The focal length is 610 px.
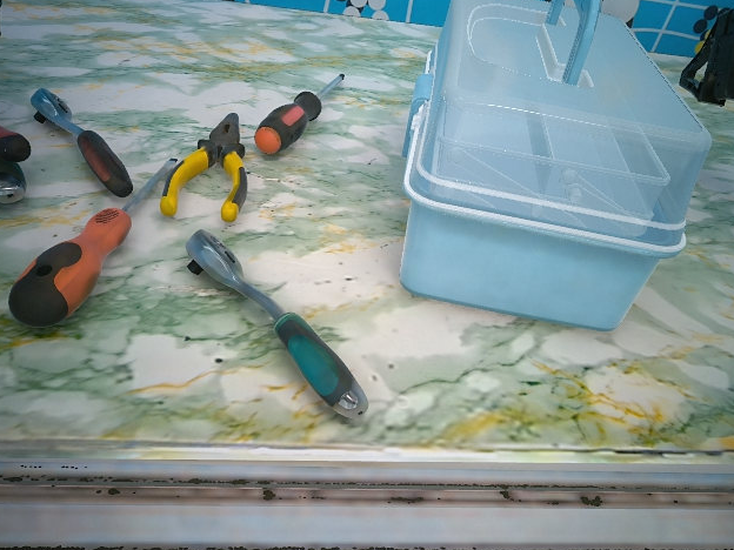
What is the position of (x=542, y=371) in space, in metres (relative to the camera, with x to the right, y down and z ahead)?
(0.097, 0.054, 0.337)

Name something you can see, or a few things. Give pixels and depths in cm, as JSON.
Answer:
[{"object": "red handled ratchet wrench", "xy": [104, 160], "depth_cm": 40.8}, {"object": "green handled ratchet wrench", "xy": [335, 387], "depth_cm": 28.2}, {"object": "light blue tool box", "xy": [565, 196], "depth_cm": 31.2}]

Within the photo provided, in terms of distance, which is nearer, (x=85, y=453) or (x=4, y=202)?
(x=85, y=453)

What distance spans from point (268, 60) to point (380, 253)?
0.352 meters

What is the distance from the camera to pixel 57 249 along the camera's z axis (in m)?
0.316

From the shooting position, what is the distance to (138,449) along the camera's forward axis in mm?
265

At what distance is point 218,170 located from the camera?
1.509 feet

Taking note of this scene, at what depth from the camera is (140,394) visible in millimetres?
289

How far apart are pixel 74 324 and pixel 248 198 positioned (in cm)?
15.9

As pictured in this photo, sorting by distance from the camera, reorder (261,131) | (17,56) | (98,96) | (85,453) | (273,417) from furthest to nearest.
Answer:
1. (17,56)
2. (98,96)
3. (261,131)
4. (273,417)
5. (85,453)

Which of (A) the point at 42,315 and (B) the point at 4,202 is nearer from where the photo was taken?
(A) the point at 42,315

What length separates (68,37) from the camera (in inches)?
24.86

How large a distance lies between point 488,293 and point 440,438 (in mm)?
103

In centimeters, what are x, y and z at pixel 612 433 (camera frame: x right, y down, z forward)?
(12.5, 8.0, 30.9)

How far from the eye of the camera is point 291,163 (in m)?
0.484

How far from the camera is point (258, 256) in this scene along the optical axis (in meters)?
0.384

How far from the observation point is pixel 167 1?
77.1 centimetres

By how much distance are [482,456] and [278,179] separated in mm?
266
